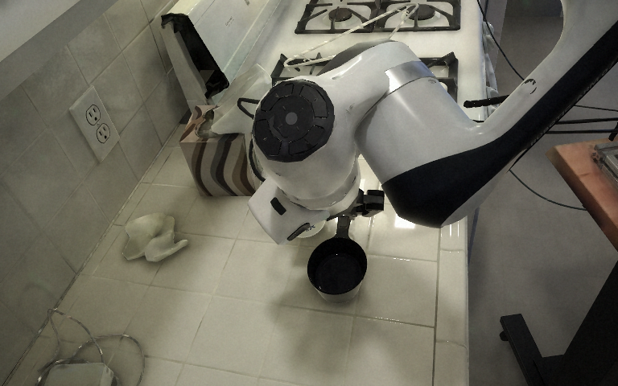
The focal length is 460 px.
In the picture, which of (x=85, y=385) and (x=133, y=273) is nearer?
(x=85, y=385)

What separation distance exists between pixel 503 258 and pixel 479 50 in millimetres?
946

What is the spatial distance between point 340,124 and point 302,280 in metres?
0.40

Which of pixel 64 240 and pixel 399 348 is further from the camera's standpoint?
pixel 64 240

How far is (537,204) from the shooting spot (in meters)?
1.93

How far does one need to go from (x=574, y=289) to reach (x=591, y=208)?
905 mm

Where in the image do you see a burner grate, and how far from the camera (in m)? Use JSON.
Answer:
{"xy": [457, 13], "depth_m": 1.252}

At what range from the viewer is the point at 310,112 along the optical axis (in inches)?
14.05

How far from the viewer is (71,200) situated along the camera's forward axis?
0.74m

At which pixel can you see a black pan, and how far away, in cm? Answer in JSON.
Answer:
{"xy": [327, 264], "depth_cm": 70.4}

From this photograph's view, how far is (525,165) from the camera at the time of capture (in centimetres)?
210.3

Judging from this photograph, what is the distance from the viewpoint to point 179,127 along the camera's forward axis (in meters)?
1.03

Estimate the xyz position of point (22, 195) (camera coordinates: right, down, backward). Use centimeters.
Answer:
(-40.7, 0.4, -65.0)

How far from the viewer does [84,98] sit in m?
0.74

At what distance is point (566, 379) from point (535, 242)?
734 millimetres

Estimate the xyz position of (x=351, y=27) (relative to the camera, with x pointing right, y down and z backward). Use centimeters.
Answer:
(12.3, -48.1, -133.2)

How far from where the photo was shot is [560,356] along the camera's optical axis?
1.38 metres

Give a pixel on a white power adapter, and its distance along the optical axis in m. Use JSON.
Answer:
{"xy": [63, 378], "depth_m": 0.602}

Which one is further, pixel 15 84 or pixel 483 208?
pixel 483 208

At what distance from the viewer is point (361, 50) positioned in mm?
407

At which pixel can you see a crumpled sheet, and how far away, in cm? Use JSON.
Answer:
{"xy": [153, 236], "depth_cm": 78.8}
